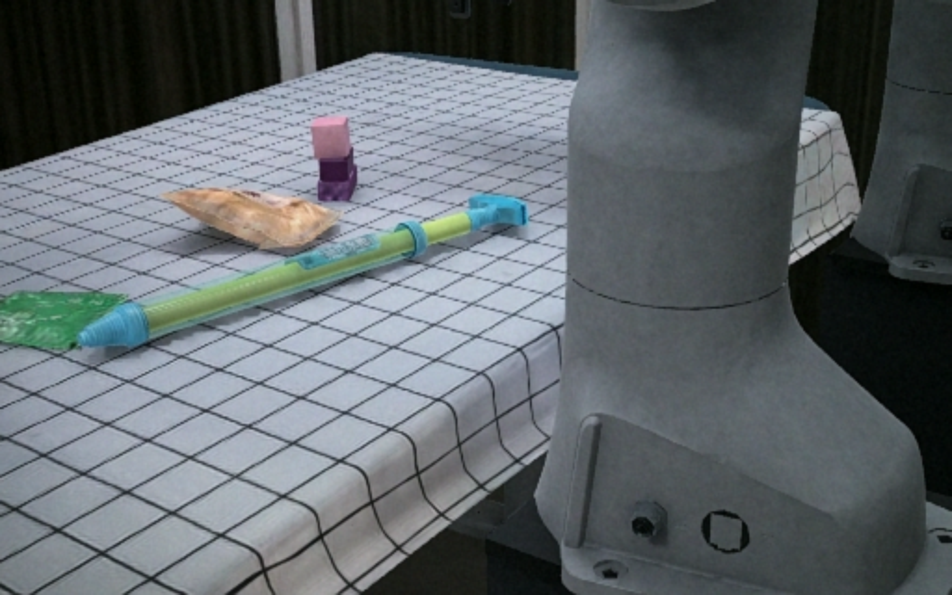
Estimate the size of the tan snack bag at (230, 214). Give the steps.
Physical size ≈ 12.8 cm
Edge pixels: (174, 205), (323, 230)
Size in pixels = sqrt((323 - 174)^2 + (230 - 205)^2) = 151 px
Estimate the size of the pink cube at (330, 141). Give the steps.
Physical size ≈ 3.9 cm
Edge pixels: (329, 117), (332, 157)
Size in pixels = sqrt((332 - 329)^2 + (157 - 117)^2) = 40 px
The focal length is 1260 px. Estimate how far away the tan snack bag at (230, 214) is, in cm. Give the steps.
Depth = focal length * physical size / size in pixels = 1260 * 12.8 / 151 = 106.8 cm
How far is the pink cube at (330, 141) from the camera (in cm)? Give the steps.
Depth = focal length * physical size / size in pixels = 1260 * 3.9 / 40 = 122.8 cm
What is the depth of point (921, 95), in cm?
97.6
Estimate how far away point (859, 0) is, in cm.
191.5
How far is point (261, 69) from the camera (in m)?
1.845
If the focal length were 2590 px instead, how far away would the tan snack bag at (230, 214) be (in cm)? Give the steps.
Depth = focal length * physical size / size in pixels = 2590 * 12.8 / 151 = 219.5 cm
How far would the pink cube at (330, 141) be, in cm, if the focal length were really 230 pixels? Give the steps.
Depth = focal length * physical size / size in pixels = 230 * 3.9 / 40 = 22.4 cm
